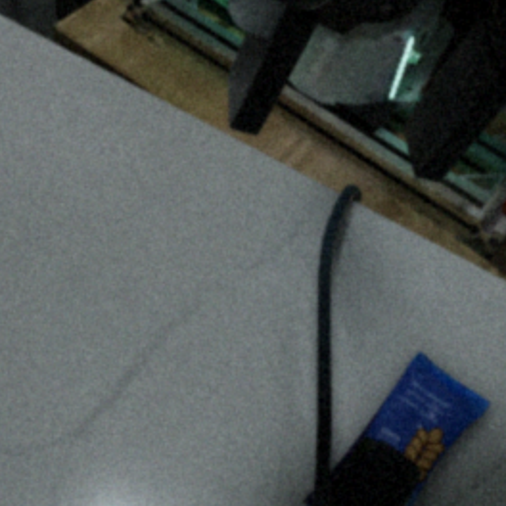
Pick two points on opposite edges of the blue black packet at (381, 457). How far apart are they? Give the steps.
Actual span ≈ 4.5 cm
Opposite edges: (355, 440), (423, 485)
Apparent span = √((423 - 355)² + (485 - 440)²) = 82 px
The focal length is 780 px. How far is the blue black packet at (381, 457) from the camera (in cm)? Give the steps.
Depth = focal length · actual span / apparent span = 780 · 4.5 / 82 = 42.8 cm
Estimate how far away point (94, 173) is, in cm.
53.5
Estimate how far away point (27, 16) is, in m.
1.322
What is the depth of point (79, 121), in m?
0.561
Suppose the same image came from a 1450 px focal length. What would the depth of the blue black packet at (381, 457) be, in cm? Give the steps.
Depth = focal length · actual span / apparent span = 1450 · 4.5 / 82 = 79.6 cm
